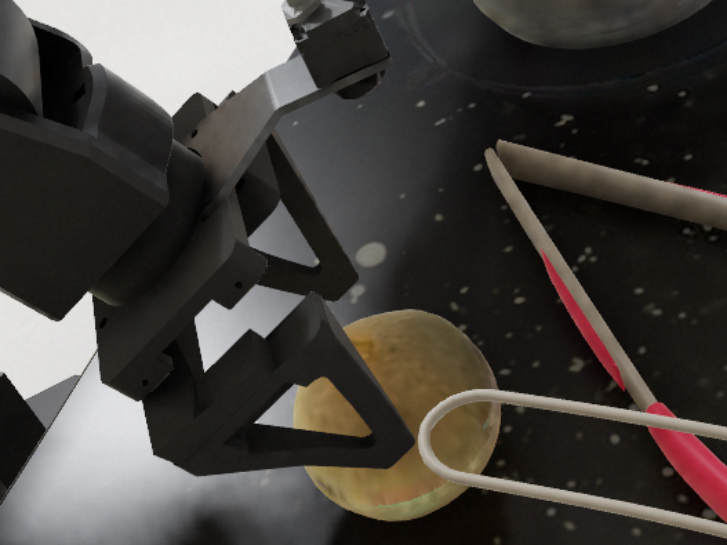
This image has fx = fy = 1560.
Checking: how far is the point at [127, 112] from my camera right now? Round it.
48 cm
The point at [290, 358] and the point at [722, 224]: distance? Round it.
24 cm
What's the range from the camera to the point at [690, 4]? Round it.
71 cm
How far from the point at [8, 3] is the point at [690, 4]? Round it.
35 cm
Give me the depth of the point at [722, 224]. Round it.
63 cm
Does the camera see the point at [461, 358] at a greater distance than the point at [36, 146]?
yes
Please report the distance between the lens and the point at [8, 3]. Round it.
49 cm
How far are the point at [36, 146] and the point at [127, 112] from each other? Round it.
4 cm
